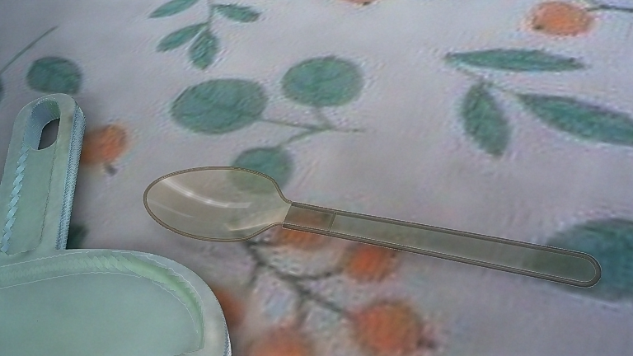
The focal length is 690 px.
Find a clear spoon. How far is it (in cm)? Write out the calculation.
Position in the image: (209, 199)
Edge pixels: (143, 194), (524, 241)
Span in the image = √((524 − 143)² + (241 − 194)²) = 384 px
Real span ≈ 11.3 cm
Distance from the camera = focal length × real span / span in the image = 690 × 11.3 / 384 = 20.3 cm
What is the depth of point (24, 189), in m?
0.222
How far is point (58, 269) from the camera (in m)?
0.196
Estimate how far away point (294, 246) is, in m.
0.200
